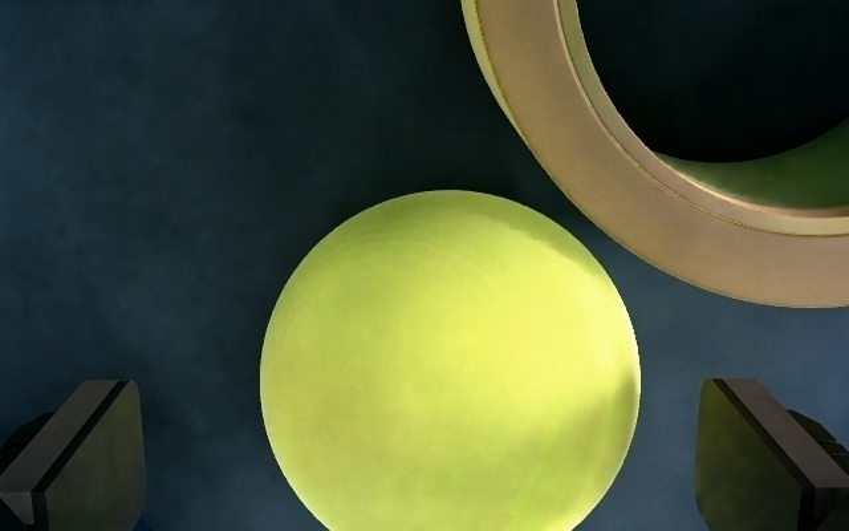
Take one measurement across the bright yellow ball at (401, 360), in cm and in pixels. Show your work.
True size ≈ 5.9 cm
Opposite edges: (261, 360), (639, 360)
Apparent size = 639 - 261 = 378 px
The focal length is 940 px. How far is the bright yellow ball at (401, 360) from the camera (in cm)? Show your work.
Distance from the camera = focal length × true size / apparent size = 940 × 5.9 / 378 = 14.7 cm
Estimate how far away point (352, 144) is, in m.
0.186
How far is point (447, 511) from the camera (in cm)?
13.6
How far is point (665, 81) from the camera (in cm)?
18.3
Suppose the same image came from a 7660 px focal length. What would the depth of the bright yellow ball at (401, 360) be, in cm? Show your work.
Distance from the camera = focal length × true size / apparent size = 7660 × 5.9 / 378 = 119.6 cm
